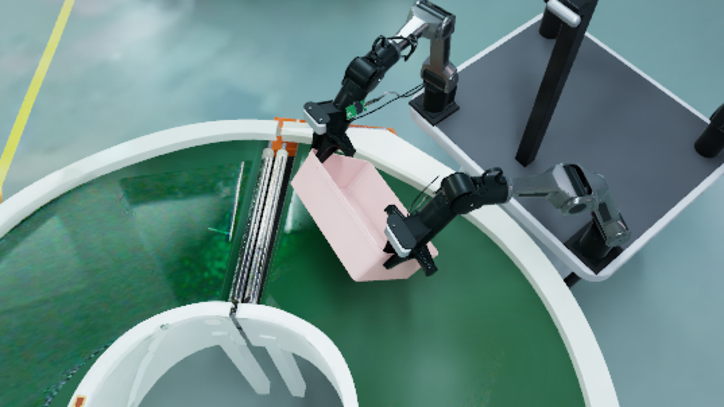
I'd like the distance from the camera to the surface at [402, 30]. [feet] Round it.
Approx. 4 ft.
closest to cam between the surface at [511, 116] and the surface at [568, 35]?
The surface at [568, 35].
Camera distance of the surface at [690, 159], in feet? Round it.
Approx. 5 ft.
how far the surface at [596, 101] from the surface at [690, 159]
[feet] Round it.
Approx. 1 ft.
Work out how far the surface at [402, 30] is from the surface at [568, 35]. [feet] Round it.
Approx. 1 ft.
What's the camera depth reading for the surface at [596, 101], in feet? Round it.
Approx. 6 ft.
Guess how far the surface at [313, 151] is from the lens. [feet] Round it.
Approx. 4 ft.
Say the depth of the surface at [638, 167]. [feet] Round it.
Approx. 5 ft.
